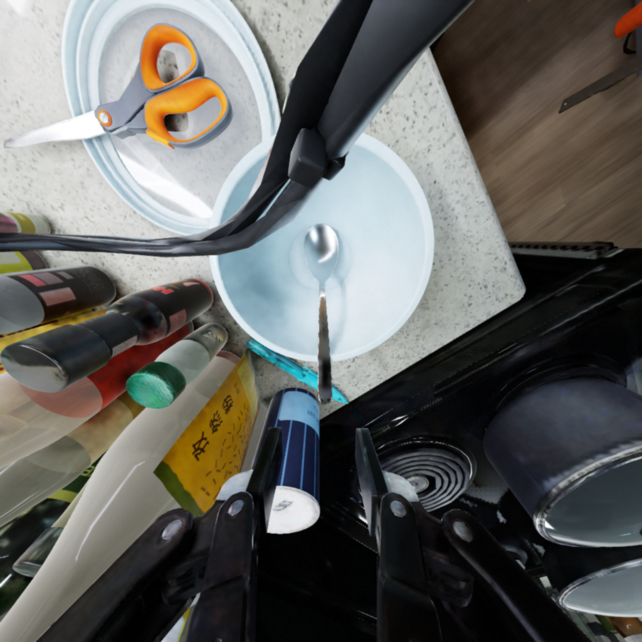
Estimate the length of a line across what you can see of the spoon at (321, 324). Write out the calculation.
Physical size: about 19.4 cm
Opposite edges: (321, 223), (321, 403)
Size in the image = 403 - 223 = 180 px
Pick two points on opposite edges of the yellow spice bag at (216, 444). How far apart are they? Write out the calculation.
Physical size: about 15.3 cm
Opposite edges: (175, 499), (258, 391)
Size in the image = sqrt((258 - 175)^2 + (499 - 391)^2) = 136 px
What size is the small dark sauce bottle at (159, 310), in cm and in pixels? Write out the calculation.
Physical size: about 11.9 cm
Opposite edges: (98, 335), (211, 290)
Size in the image = sqrt((211 - 98)^2 + (335 - 290)^2) = 122 px
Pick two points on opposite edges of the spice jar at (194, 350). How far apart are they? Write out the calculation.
Physical size: about 4.0 cm
Opposite edges: (182, 338), (208, 364)
Size in the image = sqrt((208 - 182)^2 + (364 - 338)^2) = 37 px
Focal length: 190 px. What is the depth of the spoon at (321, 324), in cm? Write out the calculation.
Depth = focal length * physical size / size in the image = 190 * 19.4 / 180 = 20.5 cm
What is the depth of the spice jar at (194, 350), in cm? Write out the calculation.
Depth = focal length * physical size / size in the image = 190 * 4.0 / 37 = 20.5 cm
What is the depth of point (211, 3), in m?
0.148
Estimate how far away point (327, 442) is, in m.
0.296
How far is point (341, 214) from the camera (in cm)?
20.2
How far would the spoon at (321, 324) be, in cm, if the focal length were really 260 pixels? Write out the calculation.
Depth = focal length * physical size / size in the image = 260 * 19.4 / 180 = 28.0 cm
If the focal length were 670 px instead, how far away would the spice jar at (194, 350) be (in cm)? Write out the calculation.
Depth = focal length * physical size / size in the image = 670 * 4.0 / 37 = 72.4 cm
